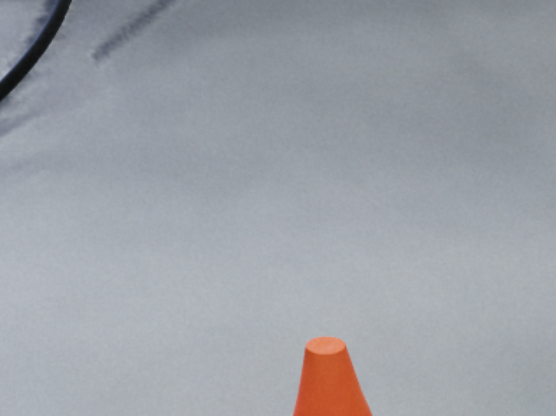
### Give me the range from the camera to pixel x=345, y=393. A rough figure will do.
52 centimetres.

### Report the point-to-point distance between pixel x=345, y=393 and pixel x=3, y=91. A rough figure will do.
153 centimetres or so.

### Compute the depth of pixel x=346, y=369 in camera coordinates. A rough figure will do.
I'd say 52 centimetres.

